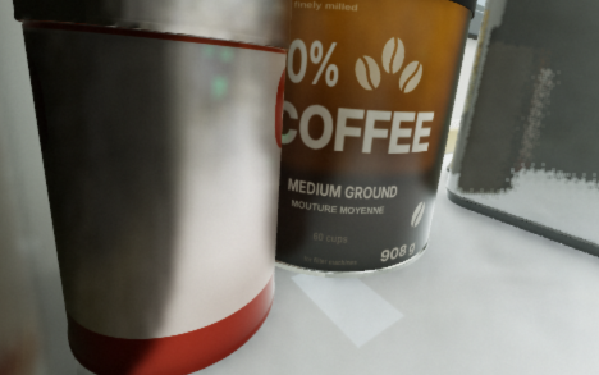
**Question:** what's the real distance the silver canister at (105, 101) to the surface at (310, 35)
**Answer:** 3.6 in

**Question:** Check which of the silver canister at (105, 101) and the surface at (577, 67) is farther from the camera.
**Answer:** the surface at (577, 67)

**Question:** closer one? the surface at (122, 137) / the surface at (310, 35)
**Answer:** the surface at (122, 137)

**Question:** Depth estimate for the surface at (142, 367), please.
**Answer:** 4.9 in

